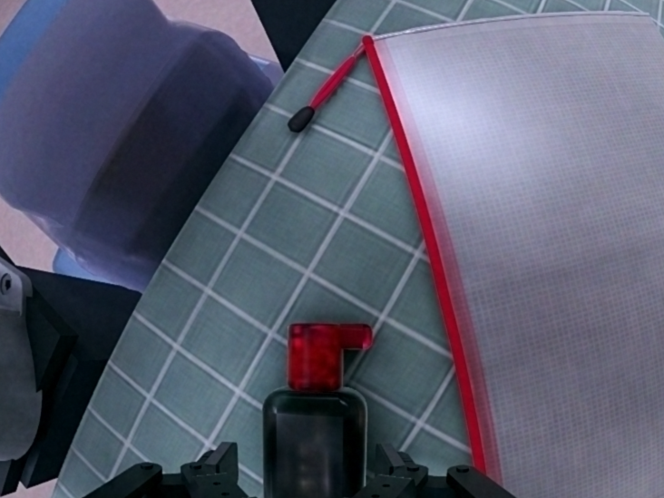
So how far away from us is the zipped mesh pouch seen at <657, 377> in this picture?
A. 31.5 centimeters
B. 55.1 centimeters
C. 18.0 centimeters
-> C
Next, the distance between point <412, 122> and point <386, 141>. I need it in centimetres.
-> 1.9 centimeters
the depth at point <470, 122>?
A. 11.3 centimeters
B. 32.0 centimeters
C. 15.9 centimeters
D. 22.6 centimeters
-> D
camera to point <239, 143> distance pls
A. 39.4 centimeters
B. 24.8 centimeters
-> B
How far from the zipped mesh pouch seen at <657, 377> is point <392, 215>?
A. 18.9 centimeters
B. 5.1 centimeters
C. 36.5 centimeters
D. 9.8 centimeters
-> A
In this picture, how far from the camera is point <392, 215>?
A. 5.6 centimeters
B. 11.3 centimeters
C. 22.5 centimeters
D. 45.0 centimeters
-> C
